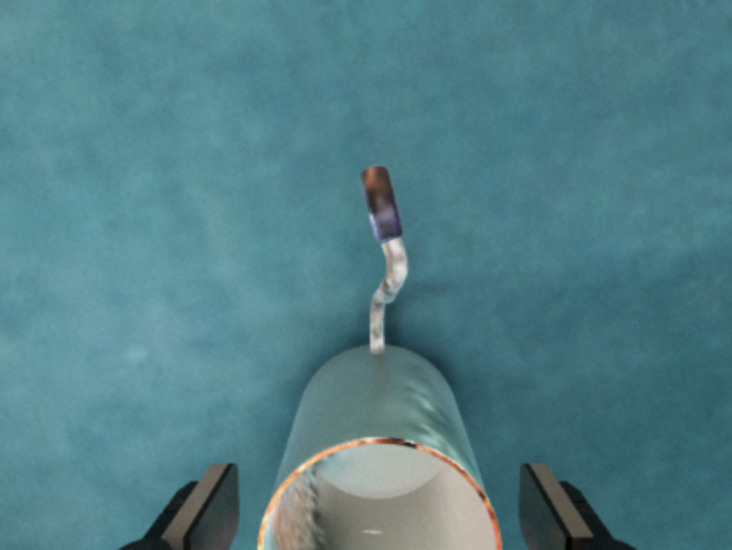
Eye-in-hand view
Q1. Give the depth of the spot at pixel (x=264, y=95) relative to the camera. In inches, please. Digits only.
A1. 8

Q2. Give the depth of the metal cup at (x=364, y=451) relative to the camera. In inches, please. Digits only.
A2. 8

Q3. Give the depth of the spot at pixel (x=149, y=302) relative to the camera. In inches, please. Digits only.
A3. 8

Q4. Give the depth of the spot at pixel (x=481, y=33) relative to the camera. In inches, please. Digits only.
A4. 7

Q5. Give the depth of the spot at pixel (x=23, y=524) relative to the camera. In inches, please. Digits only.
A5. 9

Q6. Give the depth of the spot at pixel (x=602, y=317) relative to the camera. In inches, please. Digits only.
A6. 8

